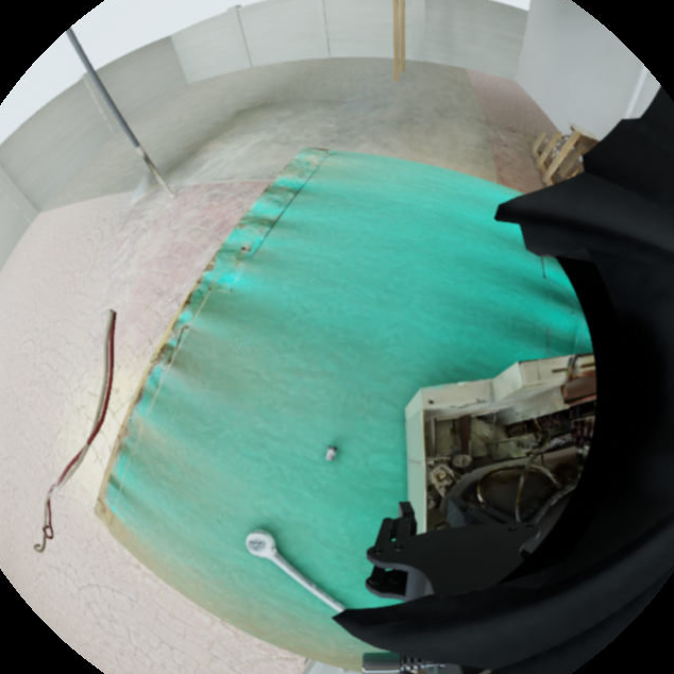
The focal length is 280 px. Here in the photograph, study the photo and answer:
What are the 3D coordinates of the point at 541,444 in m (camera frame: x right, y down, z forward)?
(0.177, 0.093, 0.187)

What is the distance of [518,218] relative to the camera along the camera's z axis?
1.4cm

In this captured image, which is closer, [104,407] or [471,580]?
[471,580]

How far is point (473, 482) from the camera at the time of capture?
0.208m

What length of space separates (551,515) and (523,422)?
161 millimetres

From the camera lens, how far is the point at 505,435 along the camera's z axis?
0.280 metres

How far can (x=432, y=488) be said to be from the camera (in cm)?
26.8

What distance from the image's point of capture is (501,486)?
0.186m

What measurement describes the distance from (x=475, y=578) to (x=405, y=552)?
3.7cm

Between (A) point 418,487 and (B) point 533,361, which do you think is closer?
(B) point 533,361

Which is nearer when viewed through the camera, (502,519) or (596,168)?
(596,168)

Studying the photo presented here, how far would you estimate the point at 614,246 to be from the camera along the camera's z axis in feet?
0.043

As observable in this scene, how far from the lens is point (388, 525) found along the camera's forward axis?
0.441 ft

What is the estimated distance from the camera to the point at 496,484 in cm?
19.0

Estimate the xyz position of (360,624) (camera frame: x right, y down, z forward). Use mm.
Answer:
(1, 16, 10)

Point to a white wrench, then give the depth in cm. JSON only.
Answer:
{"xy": [259, 545], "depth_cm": 25.9}

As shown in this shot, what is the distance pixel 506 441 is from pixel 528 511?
9.3 centimetres
